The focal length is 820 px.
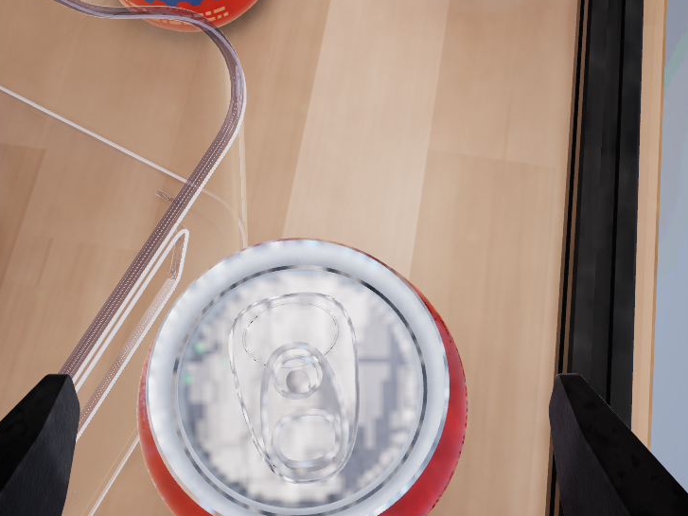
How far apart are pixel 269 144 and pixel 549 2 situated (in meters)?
0.12

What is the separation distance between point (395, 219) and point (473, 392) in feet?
0.22

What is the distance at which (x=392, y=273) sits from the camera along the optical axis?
153mm

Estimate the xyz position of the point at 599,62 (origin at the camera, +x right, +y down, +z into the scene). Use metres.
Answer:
(0.090, -0.069, 0.290)

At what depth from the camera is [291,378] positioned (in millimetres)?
148

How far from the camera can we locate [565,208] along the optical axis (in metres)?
0.29

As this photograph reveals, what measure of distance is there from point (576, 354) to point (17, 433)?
17.9 cm

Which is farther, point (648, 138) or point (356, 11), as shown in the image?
point (356, 11)

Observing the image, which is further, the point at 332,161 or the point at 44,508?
the point at 332,161

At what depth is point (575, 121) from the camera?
0.972 feet

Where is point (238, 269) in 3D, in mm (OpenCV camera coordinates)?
(-20, 2, 157)

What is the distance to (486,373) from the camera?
271 mm

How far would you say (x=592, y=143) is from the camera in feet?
0.91

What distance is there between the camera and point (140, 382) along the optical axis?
161 mm

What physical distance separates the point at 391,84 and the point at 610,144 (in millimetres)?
83

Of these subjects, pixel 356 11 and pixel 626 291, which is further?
pixel 356 11

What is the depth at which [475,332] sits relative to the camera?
0.28 m
